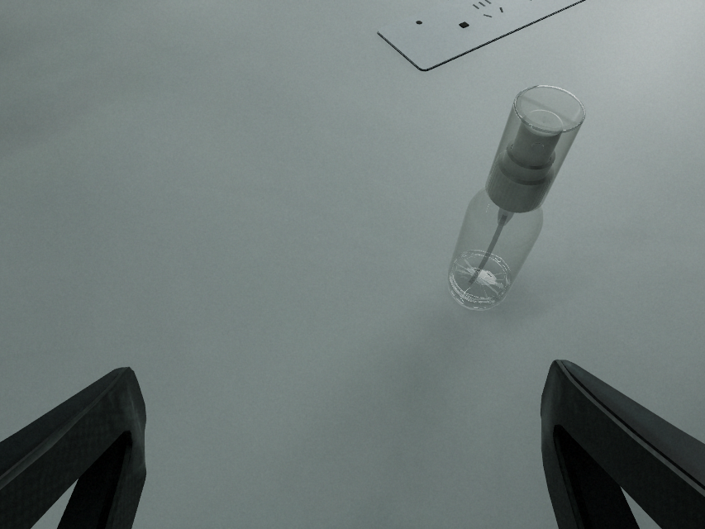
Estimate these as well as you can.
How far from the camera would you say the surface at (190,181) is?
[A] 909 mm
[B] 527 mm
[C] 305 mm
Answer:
[C] 305 mm
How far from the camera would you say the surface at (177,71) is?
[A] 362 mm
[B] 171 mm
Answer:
[A] 362 mm
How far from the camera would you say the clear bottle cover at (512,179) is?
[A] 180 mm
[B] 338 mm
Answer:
[A] 180 mm
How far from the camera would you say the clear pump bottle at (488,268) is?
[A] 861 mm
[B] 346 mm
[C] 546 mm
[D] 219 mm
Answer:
[D] 219 mm
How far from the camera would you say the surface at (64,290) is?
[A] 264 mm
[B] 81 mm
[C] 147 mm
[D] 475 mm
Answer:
[A] 264 mm
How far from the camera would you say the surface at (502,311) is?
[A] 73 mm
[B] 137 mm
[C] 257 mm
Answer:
[C] 257 mm
